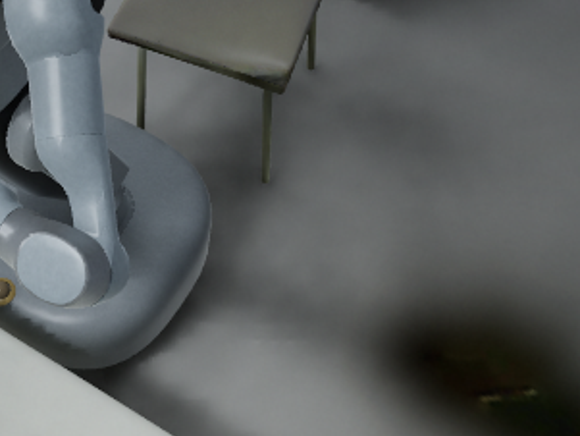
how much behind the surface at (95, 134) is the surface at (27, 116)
0.3 m.
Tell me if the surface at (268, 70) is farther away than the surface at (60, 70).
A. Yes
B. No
A.
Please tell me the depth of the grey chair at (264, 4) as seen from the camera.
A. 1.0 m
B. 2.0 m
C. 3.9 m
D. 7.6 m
B.
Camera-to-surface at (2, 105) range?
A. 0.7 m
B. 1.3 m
B.
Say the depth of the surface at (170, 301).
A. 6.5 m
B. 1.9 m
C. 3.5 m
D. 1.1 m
B.
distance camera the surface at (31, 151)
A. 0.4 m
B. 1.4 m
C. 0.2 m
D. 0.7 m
B.
